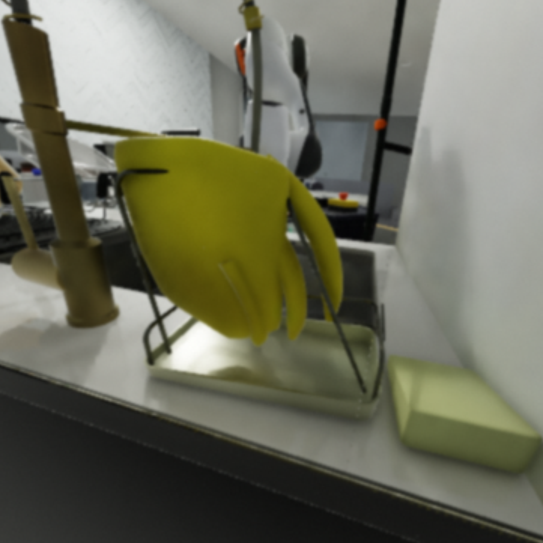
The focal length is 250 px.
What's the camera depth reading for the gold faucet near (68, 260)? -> 27.8 centimetres.
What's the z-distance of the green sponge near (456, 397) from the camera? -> 16.5 centimetres.
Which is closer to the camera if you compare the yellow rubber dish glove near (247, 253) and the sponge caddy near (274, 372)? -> The yellow rubber dish glove.
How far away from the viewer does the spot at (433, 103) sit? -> 42.1 centimetres.
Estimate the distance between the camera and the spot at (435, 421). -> 14.8 centimetres.
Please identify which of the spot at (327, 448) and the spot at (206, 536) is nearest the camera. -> The spot at (327, 448).
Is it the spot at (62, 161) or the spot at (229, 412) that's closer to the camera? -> The spot at (229, 412).
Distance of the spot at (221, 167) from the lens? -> 16.1 centimetres.
